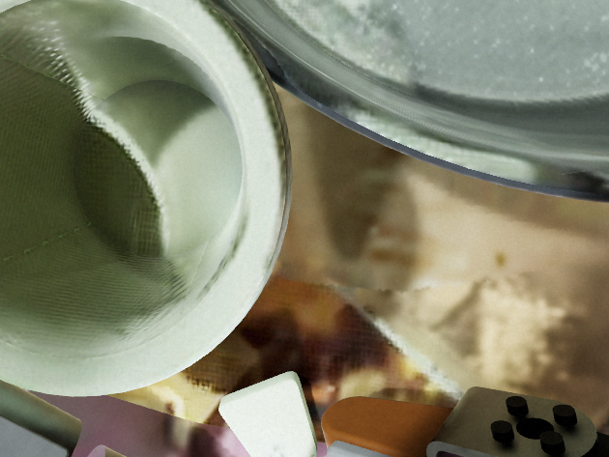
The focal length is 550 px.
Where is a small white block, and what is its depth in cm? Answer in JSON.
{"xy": [273, 441], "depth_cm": 15.6}
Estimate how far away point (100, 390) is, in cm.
9.4
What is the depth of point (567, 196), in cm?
9.7
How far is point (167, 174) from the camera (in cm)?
15.3
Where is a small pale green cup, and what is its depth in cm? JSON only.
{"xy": [29, 109], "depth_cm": 12.7}
